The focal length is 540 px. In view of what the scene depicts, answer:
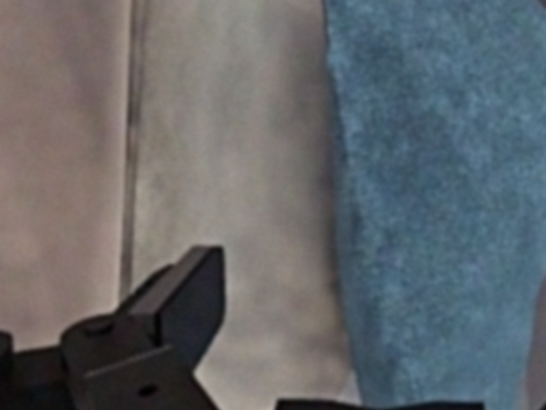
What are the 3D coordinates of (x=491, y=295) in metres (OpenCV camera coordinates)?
(0.109, 0.045, 0.263)

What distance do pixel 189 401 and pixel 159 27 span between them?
0.888ft

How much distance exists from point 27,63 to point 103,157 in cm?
5.9

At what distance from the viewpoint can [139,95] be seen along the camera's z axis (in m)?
0.316

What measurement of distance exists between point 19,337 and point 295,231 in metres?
0.160

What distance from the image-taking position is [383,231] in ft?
0.729

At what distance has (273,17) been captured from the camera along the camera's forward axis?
0.320m

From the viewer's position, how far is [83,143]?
0.221 metres

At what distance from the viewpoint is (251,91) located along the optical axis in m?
0.315

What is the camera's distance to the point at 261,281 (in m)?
0.318

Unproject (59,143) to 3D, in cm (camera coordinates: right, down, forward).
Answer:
(-7.0, -2.4, 20.5)

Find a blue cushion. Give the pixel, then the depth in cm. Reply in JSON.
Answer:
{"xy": [433, 225], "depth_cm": 23.1}

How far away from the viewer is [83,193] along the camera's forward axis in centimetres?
22.3

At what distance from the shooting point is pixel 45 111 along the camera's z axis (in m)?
0.196

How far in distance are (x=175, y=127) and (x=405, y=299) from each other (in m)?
0.155
